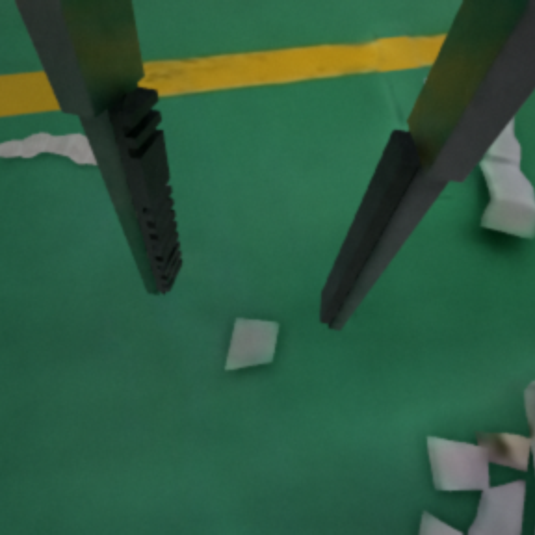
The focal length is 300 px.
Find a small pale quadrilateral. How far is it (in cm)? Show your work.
Location: (249, 342)
Edge pixels: (248, 365), (256, 319)
Apparent size = √((256 - 248)² + (365 - 319)²) = 47 px
Real size ≈ 2.3 cm
Distance = focal length × real size / apparent size = 300 × 2.3 / 47 = 14.7 cm
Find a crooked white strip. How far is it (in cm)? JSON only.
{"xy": [69, 147], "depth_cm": 20.9}
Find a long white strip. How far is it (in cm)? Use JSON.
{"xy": [504, 207], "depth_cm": 19.0}
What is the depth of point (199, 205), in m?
0.196
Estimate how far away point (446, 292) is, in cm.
17.8
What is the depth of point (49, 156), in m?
0.207
